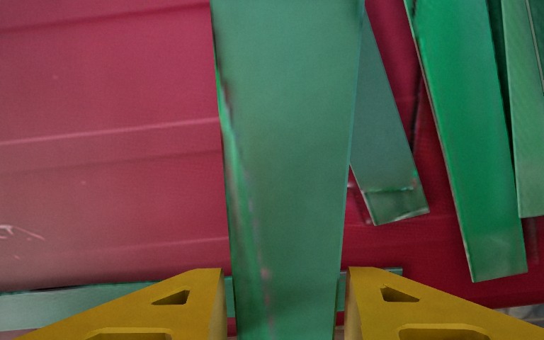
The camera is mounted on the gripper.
Q1. quick check: the green strip seen at (441, 42) left or right of the tool tip
Options: right | left
A1. right

Q2. Tell me the along-axis distance from the gripper's tips to the green strip seen at (441, 42).
Options: 4.1 cm | 6.3 cm
A2. 6.3 cm

